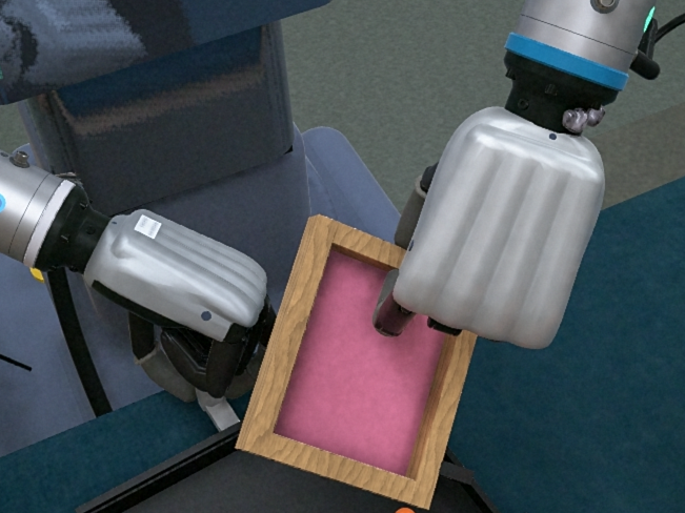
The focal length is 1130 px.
Compute the depth of the spot at pixel x=341, y=316 in camera coordinates. Answer in cm. -> 62.7 centimetres
How far is the spot at pixel x=143, y=28 from me, looking through this camera, in cm? -> 73.2 centimetres
Distance, the spot at pixel x=290, y=180 to the spot at pixel x=78, y=337, in cm? -> 21.9 centimetres
Find the distance between the spot at pixel x=405, y=74 and the camera. Answer in cm. -> 212.1 centimetres
The spot at pixel x=39, y=126 closer than the spot at pixel x=290, y=180? Write 1 for yes and 0 for no. -> 1
Of the spot at pixel x=522, y=91 and the spot at pixel x=78, y=337, which sits deeper in the scene? -> the spot at pixel x=78, y=337
